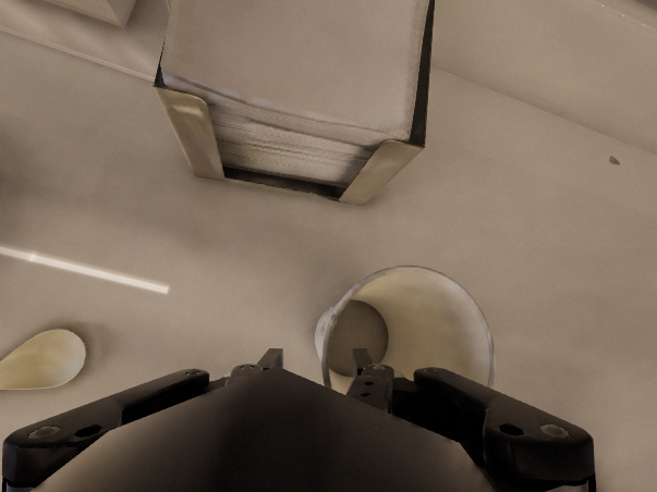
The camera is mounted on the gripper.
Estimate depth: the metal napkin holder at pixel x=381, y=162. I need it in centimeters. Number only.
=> 20.7
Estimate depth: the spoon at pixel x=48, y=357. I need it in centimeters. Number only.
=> 22.5
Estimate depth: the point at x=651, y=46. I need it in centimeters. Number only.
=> 26.0
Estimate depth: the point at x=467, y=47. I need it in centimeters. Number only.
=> 30.1
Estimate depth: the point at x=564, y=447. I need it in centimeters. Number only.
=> 7.2
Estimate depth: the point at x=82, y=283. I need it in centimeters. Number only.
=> 23.8
